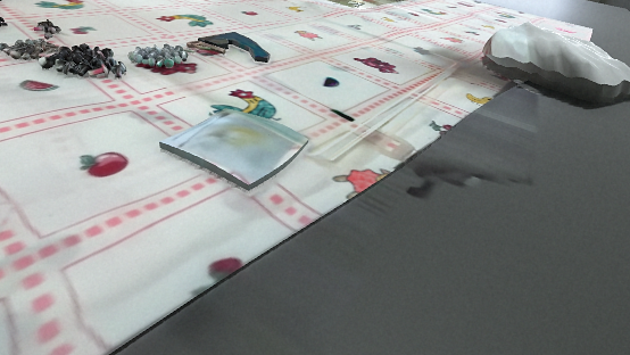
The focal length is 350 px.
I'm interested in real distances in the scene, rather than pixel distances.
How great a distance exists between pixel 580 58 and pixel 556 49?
0.062 feet

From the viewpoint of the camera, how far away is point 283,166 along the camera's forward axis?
6.13 inches

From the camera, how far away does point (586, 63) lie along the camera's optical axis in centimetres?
25.8

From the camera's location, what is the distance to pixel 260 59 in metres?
0.26

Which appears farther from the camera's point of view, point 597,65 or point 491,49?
point 491,49

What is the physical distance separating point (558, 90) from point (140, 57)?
0.33 meters

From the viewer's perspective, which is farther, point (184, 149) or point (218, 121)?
point (218, 121)

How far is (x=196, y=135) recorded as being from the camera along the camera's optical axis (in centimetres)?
16.2

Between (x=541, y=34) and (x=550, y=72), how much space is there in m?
0.04

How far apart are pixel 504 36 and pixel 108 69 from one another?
12.16 inches

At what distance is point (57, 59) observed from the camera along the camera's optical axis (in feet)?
0.67

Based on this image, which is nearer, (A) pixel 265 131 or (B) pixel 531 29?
(A) pixel 265 131

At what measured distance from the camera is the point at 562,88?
284 mm

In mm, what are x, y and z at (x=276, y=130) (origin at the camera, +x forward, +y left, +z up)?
(176, 19, 24)

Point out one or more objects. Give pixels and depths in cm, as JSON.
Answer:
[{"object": "translucent flat square", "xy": [257, 149], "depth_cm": 15.8}]

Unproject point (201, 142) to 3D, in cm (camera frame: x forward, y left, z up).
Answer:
(15.7, 5.0, 1.6)

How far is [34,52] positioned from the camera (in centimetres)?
21.3

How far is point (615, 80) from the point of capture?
10.61 inches
